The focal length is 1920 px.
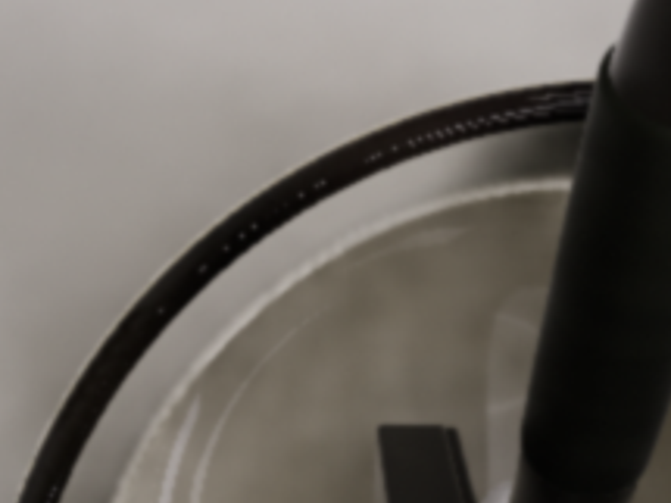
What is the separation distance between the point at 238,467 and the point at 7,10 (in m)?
0.06

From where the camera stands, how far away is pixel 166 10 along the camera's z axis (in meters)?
0.23

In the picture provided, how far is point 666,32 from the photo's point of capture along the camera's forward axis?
4.94 inches

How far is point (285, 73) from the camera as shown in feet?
0.75

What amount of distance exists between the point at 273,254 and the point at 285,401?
77mm

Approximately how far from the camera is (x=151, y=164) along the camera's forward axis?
0.23 m

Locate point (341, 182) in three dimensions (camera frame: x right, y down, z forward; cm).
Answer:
(0.0, -0.5, 14.1)

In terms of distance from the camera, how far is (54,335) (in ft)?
0.74

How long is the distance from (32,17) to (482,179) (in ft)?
0.31

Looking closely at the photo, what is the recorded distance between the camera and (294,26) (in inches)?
8.97

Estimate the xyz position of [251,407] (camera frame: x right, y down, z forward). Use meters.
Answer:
(-0.010, 0.018, 0.219)

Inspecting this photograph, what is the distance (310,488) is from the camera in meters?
0.22

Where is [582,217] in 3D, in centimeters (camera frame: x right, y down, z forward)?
(1.7, -0.2, 13.9)

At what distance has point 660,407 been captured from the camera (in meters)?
0.15

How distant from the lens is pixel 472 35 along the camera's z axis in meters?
0.23
